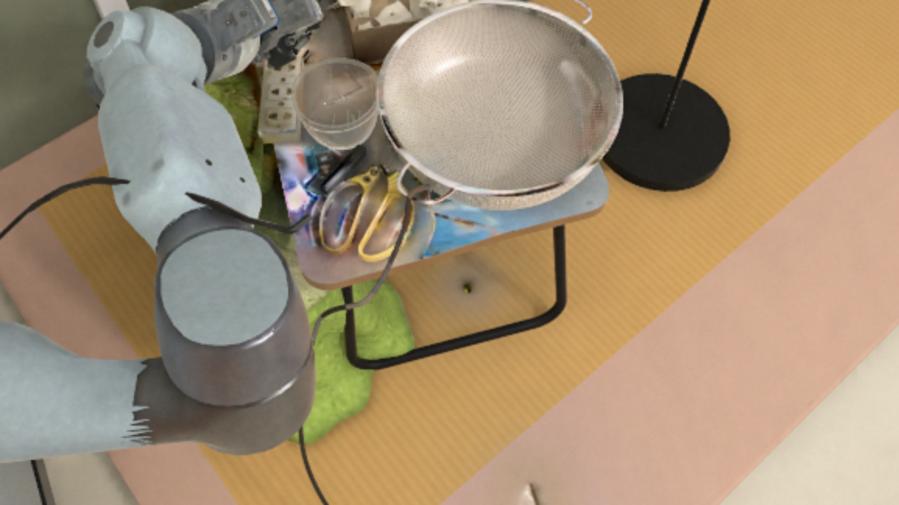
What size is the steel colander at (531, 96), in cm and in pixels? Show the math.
True size ~ 28.5 cm
Edge pixels: (386, 132), (618, 75)
Size in the image = sqrt((618 - 386)**2 + (132 - 75)**2) = 239 px
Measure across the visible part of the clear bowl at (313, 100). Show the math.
True size ~ 11.4 cm
Edge pixels: (334, 57), (334, 149)
Size in the image = 149 - 57 = 92 px
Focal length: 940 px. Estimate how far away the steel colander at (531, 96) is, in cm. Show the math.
Distance from the camera = focal length * true size / size in the image = 940 * 28.5 / 239 = 112.1 cm
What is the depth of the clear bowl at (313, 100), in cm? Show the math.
Distance from the camera = focal length * true size / size in the image = 940 * 11.4 / 92 = 116.5 cm
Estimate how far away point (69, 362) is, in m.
0.582
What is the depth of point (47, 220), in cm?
146.4
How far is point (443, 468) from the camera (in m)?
1.251
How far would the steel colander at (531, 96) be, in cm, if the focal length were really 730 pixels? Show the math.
Distance from the camera = focal length * true size / size in the image = 730 * 28.5 / 239 = 87.1 cm
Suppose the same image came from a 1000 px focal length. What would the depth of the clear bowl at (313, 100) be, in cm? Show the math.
Distance from the camera = focal length * true size / size in the image = 1000 * 11.4 / 92 = 123.9 cm
